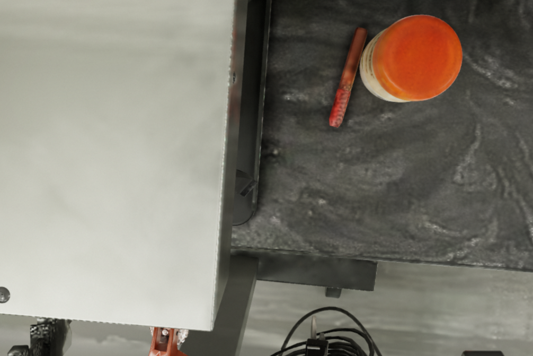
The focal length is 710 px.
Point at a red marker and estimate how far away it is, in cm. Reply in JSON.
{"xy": [352, 54], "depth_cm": 76.7}
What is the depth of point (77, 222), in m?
0.356
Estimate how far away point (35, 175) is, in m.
0.354
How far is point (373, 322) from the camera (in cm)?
170.6
